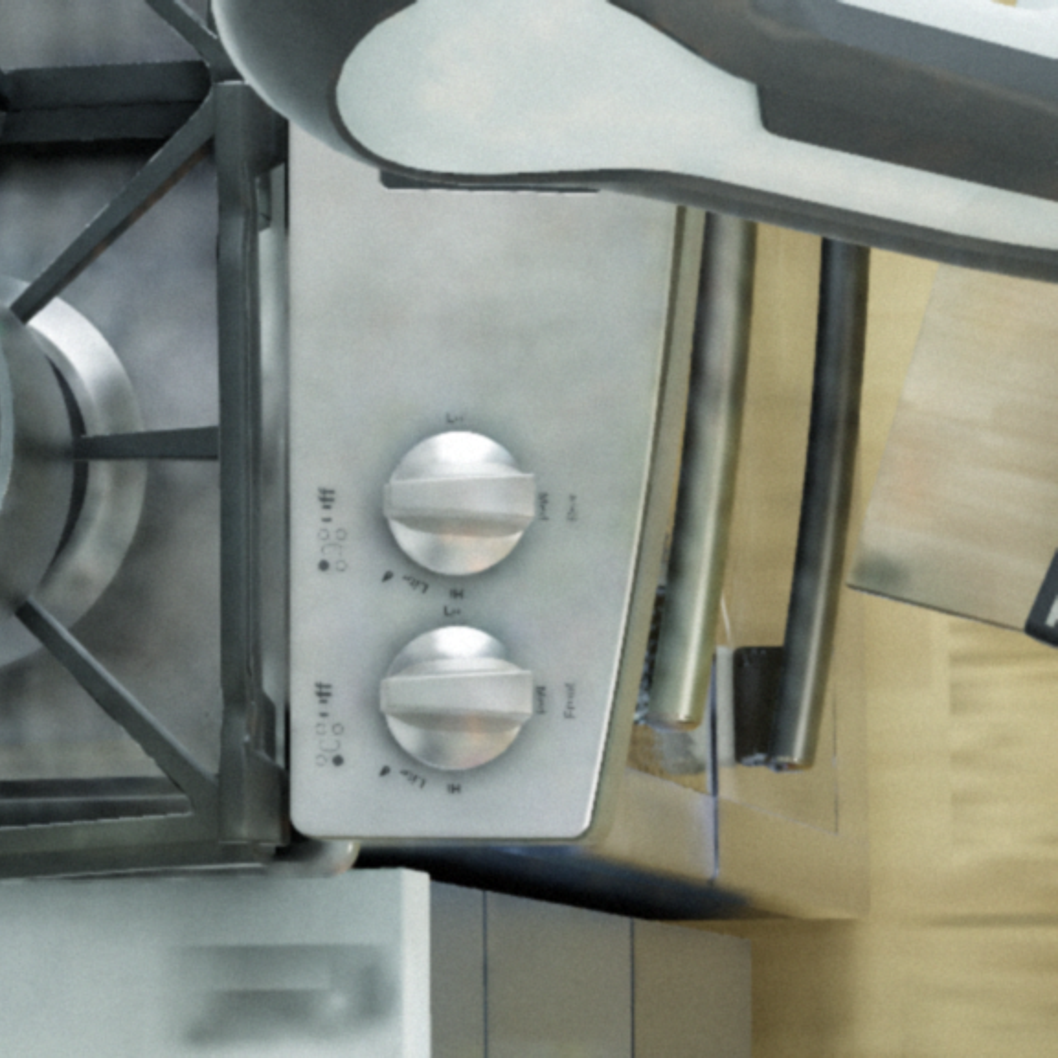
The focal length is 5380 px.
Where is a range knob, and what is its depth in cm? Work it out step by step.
Pixel: (463, 706)
Edges: (404, 646), (506, 749)
Size in the image = √((506 - 404)² + (749 - 646)²) = 145 px
Real size ≈ 5.1 cm
Distance from the camera = focal length × real size / size in the image = 5380 × 5.1 / 145 = 189.2 cm
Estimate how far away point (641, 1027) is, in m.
2.45
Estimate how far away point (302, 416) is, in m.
1.93
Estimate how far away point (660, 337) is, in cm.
194.8
